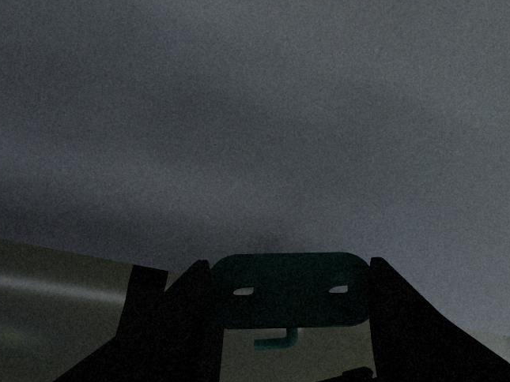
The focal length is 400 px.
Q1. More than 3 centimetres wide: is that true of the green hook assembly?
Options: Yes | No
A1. Yes

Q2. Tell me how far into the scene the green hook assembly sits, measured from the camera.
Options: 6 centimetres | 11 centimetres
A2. 11 centimetres

